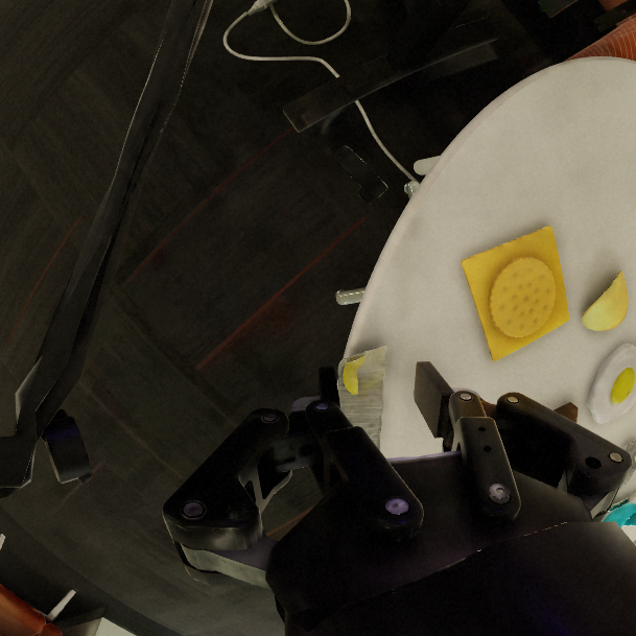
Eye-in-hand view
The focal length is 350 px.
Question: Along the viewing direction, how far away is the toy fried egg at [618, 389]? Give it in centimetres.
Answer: About 19 cm

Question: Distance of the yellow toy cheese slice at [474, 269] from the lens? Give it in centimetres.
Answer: About 17 cm

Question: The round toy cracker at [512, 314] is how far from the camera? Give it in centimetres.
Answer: About 18 cm

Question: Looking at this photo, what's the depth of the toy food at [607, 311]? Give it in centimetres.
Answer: About 18 cm

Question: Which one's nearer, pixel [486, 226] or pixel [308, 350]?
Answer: Pixel [486, 226]

